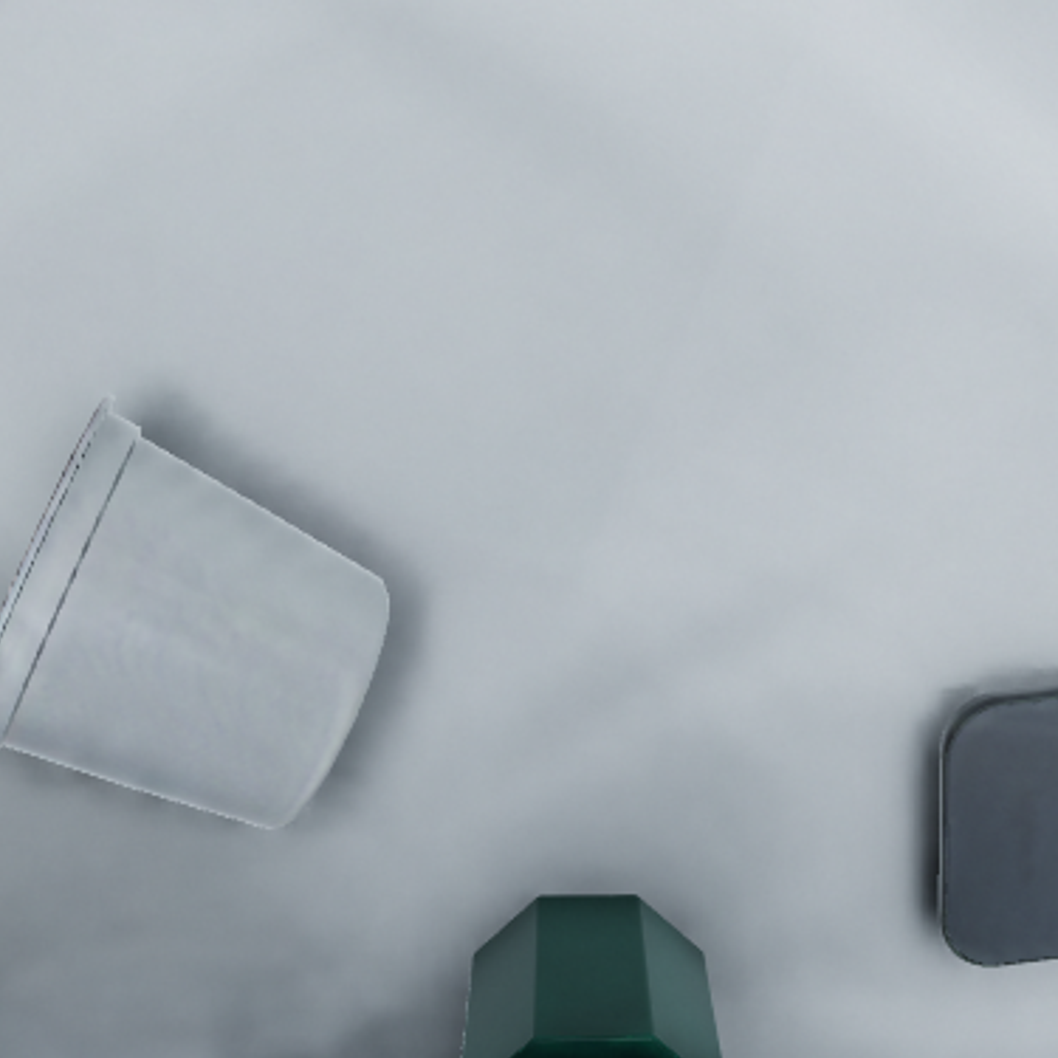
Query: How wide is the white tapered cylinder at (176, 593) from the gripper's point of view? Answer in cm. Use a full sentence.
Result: A grasp on the white tapered cylinder at (176, 593) requires a jaw opening of about 4.4 cm.
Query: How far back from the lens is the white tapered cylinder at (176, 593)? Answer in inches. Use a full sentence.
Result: In camera coordinates, the white tapered cylinder at (176, 593) has a depth of 6.6 in.
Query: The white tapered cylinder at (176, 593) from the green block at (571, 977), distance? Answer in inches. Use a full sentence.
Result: Between the white tapered cylinder at (176, 593) and the green block at (571, 977), the distance is 3.1 in.
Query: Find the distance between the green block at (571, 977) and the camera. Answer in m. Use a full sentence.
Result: The green block at (571, 977) is at a depth of 0.202 m.
